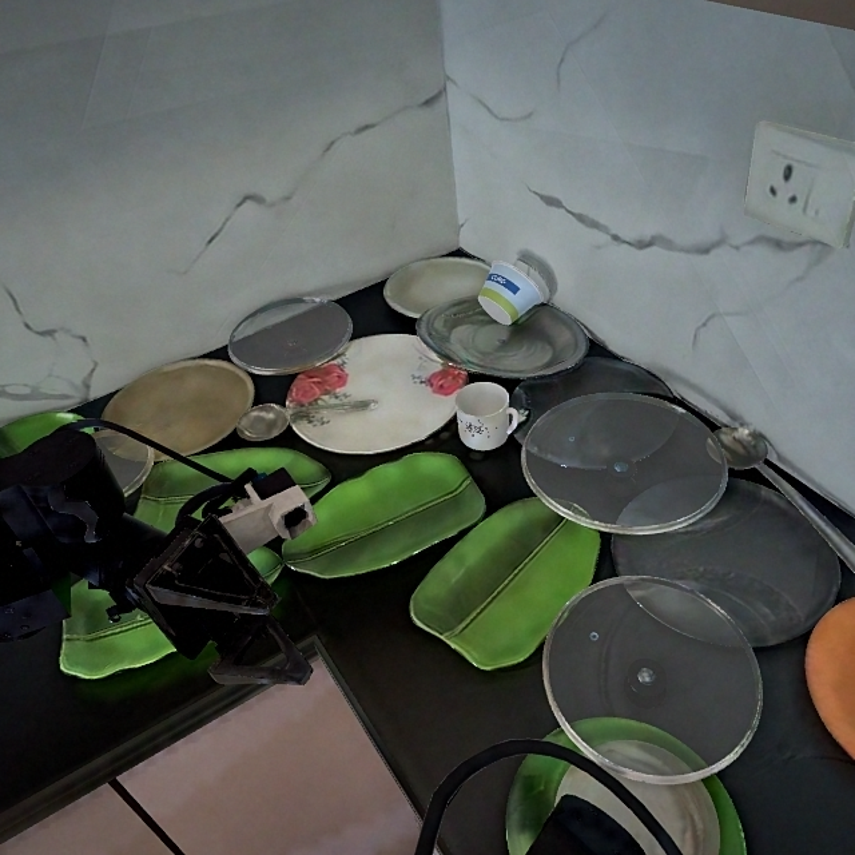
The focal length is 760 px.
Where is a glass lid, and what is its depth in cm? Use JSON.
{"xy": [625, 470], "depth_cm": 87.9}
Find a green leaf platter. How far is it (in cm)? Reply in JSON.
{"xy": [345, 540], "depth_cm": 89.1}
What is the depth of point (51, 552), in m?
0.565
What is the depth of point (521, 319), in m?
1.177
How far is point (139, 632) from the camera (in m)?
0.827
